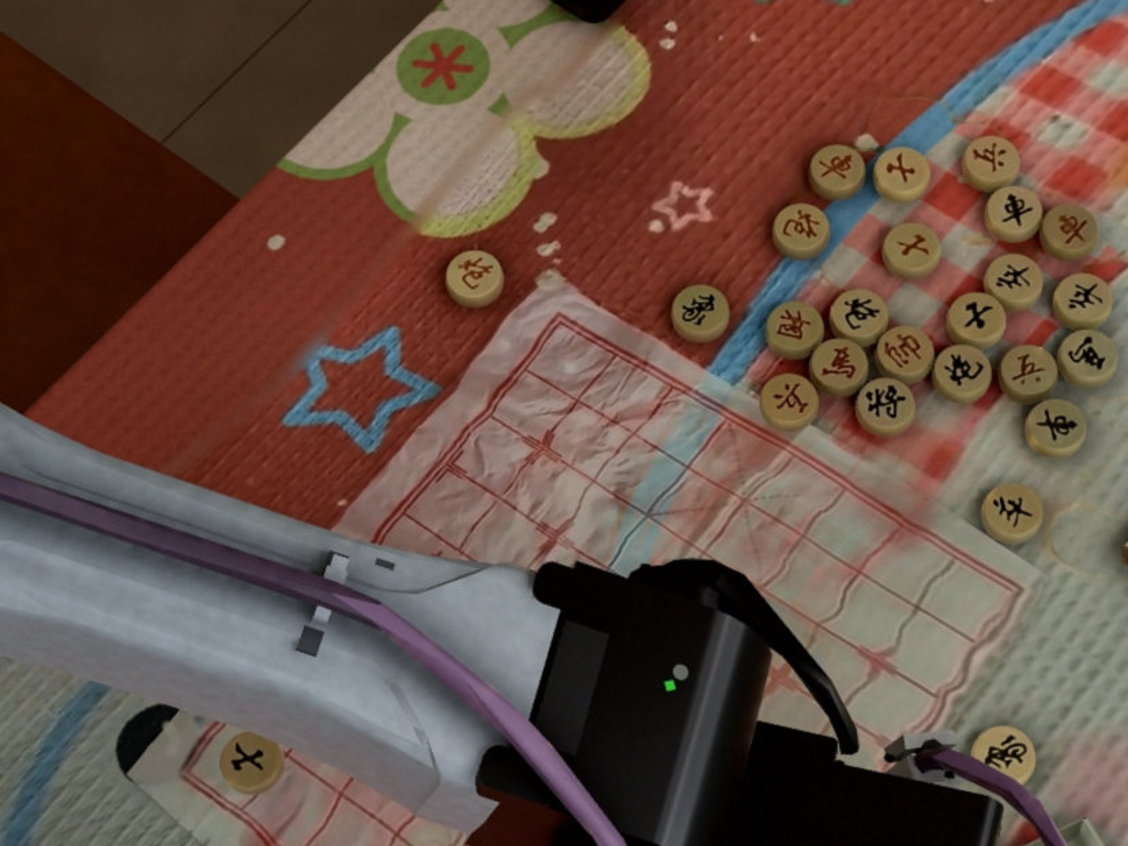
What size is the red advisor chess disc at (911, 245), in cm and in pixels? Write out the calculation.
Actual span ≈ 2.7 cm
Edges: (911, 223), (911, 280)
Apparent span = 280 - 223 = 57 px
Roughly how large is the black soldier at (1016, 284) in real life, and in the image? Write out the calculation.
Actual span ≈ 2.7 cm
Edges: (993, 261), (1034, 302)
Apparent span = sqrt((1034 - 993)^2 + (302 - 261)^2) = 58 px
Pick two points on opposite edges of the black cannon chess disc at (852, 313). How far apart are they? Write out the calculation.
Actual span ≈ 2.7 cm
Edges: (832, 305), (886, 328)
Apparent span = sqrt((886 - 832)^2 + (328 - 305)^2) = 59 px
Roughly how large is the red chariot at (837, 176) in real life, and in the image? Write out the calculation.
Actual span ≈ 2.8 cm
Edges: (837, 144), (837, 200)
Apparent span = 200 - 144 = 56 px
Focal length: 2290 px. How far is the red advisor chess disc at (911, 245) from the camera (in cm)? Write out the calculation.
Depth = focal length * actual span / apparent span = 2290 * 2.7 / 57 = 108.5 cm
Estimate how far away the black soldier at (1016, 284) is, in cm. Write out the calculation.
Depth = focal length * actual span / apparent span = 2290 * 2.7 / 58 = 106.6 cm
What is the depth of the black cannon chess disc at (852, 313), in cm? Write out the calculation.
Depth = focal length * actual span / apparent span = 2290 * 2.7 / 59 = 104.8 cm
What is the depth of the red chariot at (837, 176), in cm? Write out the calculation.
Depth = focal length * actual span / apparent span = 2290 * 2.8 / 56 = 114.5 cm
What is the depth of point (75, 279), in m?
1.466
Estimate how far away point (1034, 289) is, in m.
1.040
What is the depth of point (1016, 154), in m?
1.071
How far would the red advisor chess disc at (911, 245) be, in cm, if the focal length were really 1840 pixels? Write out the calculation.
Depth = focal length * actual span / apparent span = 1840 * 2.7 / 57 = 87.2 cm
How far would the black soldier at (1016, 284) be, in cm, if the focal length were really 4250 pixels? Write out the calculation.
Depth = focal length * actual span / apparent span = 4250 * 2.7 / 58 = 197.8 cm
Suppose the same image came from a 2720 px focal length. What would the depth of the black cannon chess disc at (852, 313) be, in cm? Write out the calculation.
Depth = focal length * actual span / apparent span = 2720 * 2.7 / 59 = 124.5 cm
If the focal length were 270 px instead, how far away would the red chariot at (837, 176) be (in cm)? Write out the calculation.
Depth = focal length * actual span / apparent span = 270 * 2.8 / 56 = 13.5 cm
